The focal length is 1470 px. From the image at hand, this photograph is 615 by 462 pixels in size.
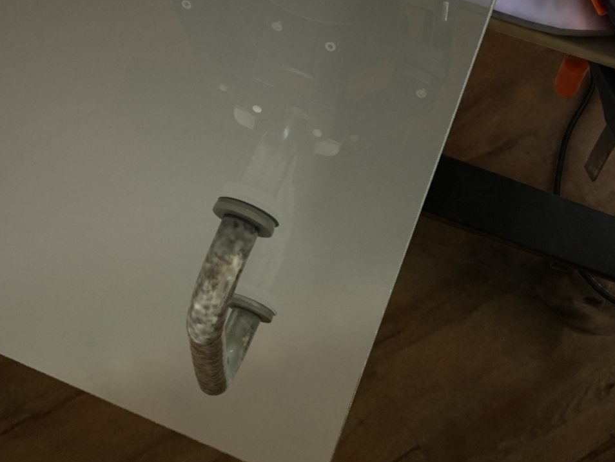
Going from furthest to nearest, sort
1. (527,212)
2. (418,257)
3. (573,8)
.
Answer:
(418,257) > (527,212) > (573,8)

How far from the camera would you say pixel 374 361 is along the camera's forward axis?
1.867 metres

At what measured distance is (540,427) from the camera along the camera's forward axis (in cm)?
184.9

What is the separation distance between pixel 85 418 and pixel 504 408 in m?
0.525

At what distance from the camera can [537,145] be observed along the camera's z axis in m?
1.951

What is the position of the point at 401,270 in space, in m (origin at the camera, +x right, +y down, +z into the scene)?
(0.122, 0.051, 1.900)

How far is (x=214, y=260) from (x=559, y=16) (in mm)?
538

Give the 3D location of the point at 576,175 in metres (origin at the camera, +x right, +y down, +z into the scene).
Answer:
(0.354, -0.073, 1.941)

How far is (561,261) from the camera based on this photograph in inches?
69.79

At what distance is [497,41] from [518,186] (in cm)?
28.4

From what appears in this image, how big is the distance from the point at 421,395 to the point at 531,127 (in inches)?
15.39

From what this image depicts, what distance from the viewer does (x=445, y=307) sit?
6.195ft

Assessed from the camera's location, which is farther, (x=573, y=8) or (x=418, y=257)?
(x=418, y=257)

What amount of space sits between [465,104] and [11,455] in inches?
29.22

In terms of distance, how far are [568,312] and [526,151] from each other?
8.76 inches

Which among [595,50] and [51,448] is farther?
[51,448]

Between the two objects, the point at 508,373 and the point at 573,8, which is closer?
the point at 573,8

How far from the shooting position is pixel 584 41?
1.146 metres

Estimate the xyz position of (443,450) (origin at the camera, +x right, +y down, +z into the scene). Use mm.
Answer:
(170, 273, 1838)

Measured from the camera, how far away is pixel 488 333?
6.170ft

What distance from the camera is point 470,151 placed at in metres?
1.947

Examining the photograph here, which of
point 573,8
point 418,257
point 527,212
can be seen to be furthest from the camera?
point 418,257

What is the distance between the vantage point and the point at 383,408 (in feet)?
6.072
